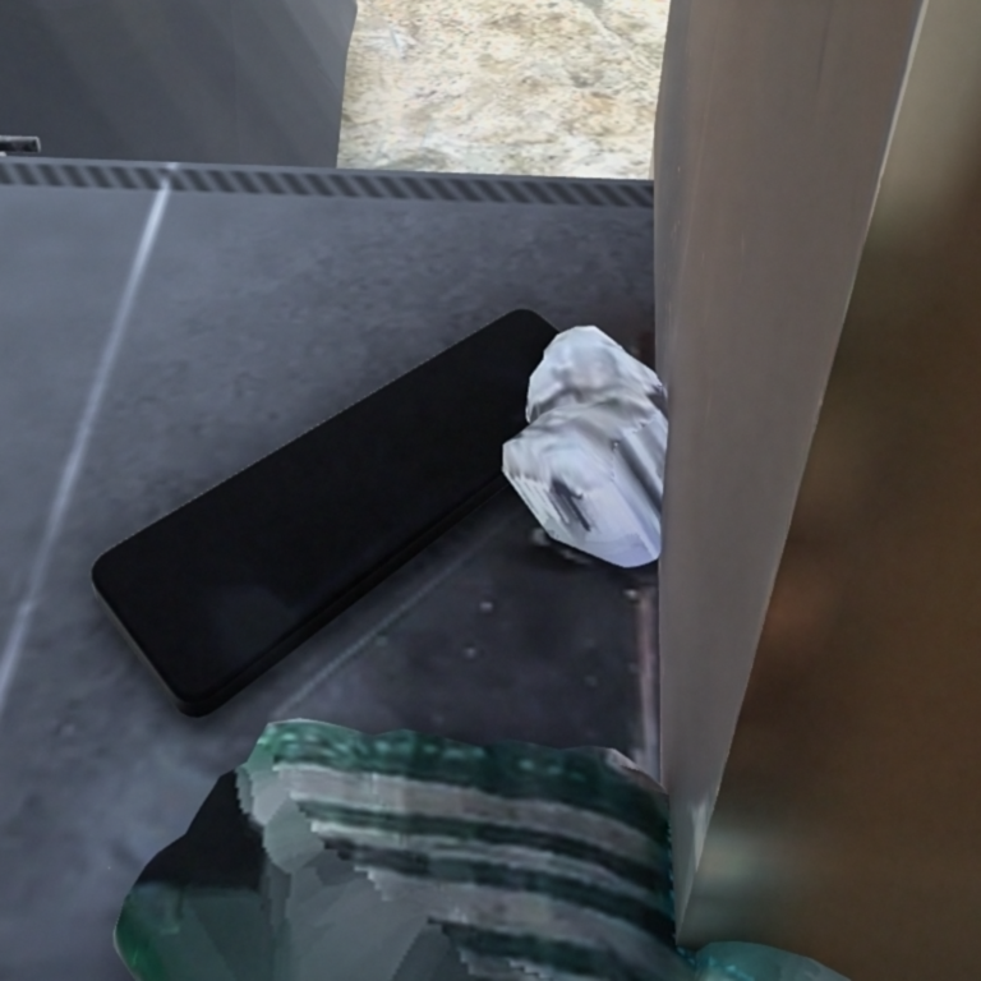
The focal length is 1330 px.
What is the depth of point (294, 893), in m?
0.232
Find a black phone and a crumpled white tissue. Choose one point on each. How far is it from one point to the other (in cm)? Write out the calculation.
Black phone: at (296, 571), depth ~ 30.5 cm
Crumpled white tissue: at (611, 463), depth ~ 31.5 cm
Difference across the image ~ 7.7 cm
Depth difference = 31.5 - 30.5 = 1.0 cm
Total distance = sqrt(difference across the image**2 + depth difference**2) = sqrt(7.7**2 + 1.0**2) = 7.8 cm
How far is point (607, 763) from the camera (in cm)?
26.8
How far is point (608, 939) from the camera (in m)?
0.232
